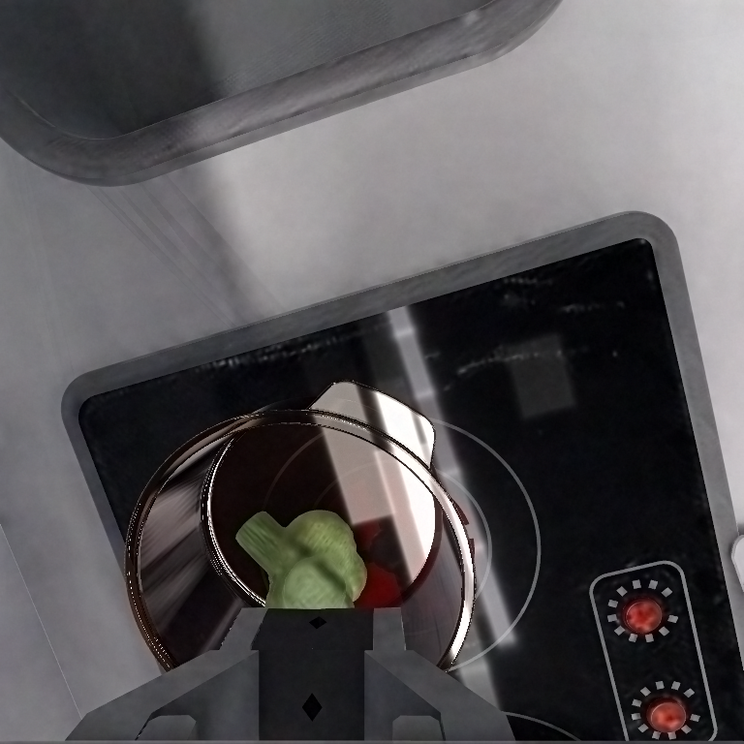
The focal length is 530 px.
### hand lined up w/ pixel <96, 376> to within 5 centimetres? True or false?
False.

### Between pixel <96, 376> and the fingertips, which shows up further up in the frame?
Pixel <96, 376>.

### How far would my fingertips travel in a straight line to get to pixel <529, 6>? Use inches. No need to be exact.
6 inches.

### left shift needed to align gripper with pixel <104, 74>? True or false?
True.

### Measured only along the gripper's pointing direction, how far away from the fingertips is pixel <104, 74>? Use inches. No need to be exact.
4 inches.

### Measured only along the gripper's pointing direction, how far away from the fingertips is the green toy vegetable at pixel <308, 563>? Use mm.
41 millimetres.

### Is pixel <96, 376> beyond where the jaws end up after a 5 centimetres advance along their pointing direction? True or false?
True.

